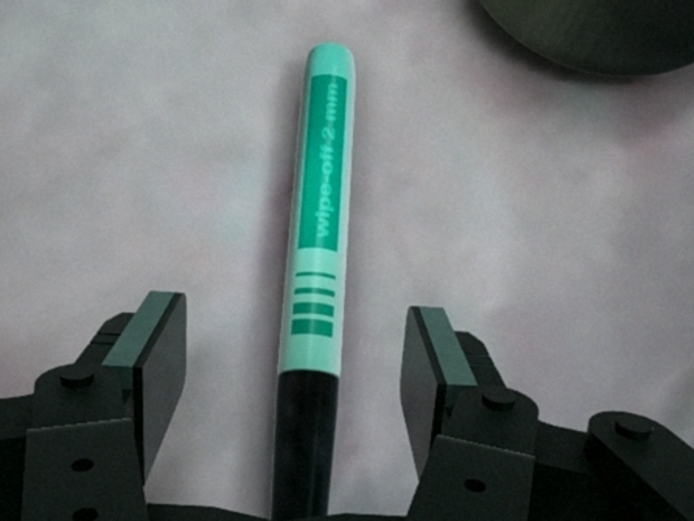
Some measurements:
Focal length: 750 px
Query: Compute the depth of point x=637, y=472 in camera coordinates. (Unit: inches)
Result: 3.9
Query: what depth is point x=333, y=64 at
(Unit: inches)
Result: 8.8
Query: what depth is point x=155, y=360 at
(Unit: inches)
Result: 5.0
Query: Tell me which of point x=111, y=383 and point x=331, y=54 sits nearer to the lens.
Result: point x=111, y=383
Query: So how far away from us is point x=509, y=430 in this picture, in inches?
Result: 4.2
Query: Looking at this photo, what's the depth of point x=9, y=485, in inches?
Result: 4.2
